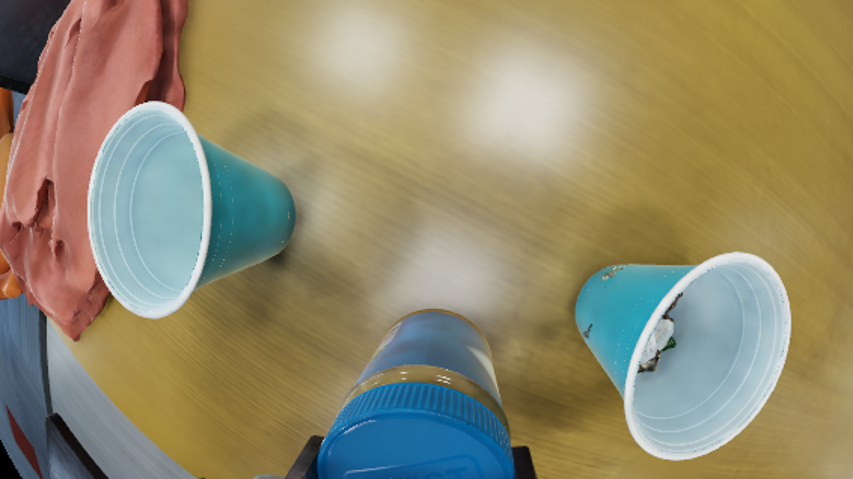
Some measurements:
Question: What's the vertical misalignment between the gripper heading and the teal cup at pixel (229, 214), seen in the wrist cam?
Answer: Up by 97 millimetres

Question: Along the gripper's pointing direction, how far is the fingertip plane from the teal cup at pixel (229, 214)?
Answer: 11 millimetres

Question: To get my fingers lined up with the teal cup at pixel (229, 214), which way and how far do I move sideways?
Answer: Left by 86 millimetres

